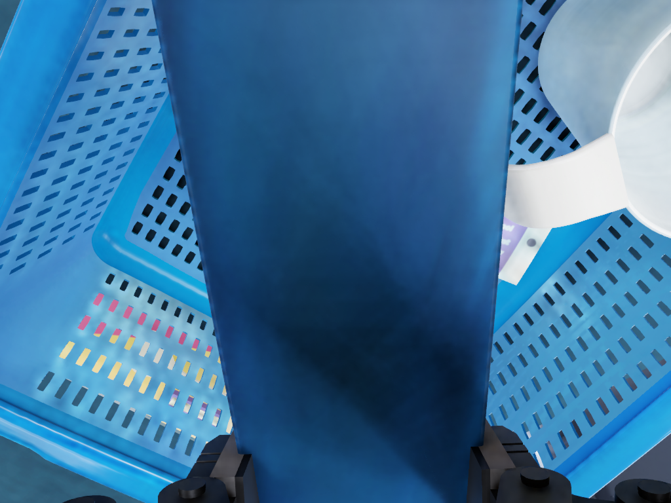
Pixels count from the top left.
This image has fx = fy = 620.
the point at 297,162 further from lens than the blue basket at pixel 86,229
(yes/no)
No
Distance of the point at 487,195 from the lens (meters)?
I'd say 0.101 m.
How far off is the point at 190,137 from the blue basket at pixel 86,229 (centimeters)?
Roughly 21.4 cm.
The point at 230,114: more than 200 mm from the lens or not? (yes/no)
No
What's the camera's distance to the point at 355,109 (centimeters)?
The depth is 9.4 cm.
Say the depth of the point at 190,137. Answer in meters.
I'd say 0.097 m.
